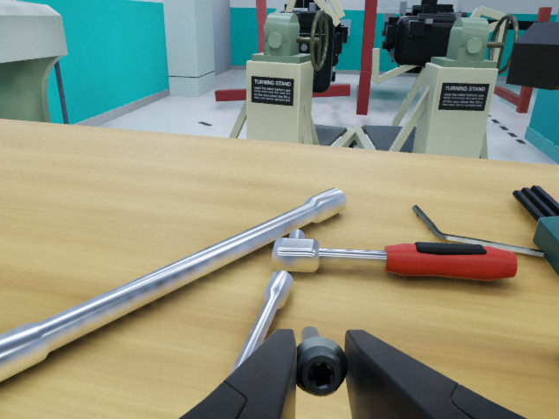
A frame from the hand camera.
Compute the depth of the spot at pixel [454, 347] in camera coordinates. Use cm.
22 cm
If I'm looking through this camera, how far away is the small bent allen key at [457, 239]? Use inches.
13 in
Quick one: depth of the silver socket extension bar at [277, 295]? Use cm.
24 cm
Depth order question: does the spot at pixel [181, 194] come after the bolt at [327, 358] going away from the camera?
yep
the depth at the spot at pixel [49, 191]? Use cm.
40 cm
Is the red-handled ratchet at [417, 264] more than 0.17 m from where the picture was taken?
yep
